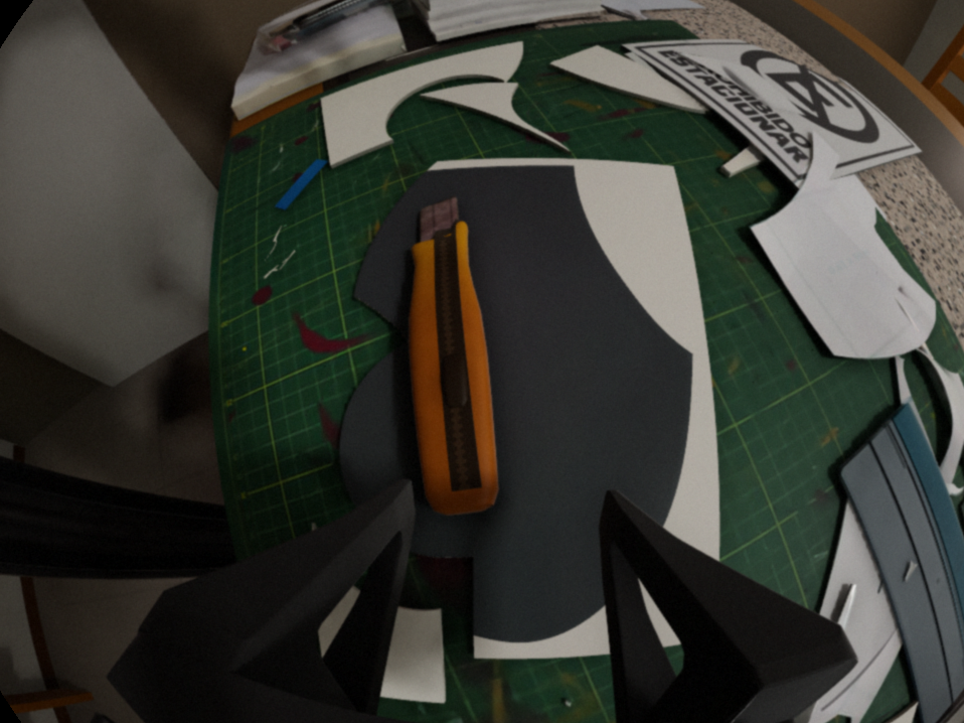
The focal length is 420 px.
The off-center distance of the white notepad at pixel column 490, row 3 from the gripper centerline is 1.0in to the left.
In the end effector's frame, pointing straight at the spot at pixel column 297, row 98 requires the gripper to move up.
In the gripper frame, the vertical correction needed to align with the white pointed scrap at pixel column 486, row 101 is 5.9in up.
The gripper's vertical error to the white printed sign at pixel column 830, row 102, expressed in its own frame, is 8.1in up.
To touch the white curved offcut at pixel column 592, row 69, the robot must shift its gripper 2.1in to the right, 7.2in up and 9.2in forward.
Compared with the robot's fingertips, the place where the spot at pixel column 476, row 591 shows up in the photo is lower.
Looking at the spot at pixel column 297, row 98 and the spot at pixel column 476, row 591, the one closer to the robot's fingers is the spot at pixel column 476, row 591.
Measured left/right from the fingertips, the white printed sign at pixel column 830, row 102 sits 11.3in to the right.
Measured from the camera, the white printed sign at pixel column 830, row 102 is 9.9in away.
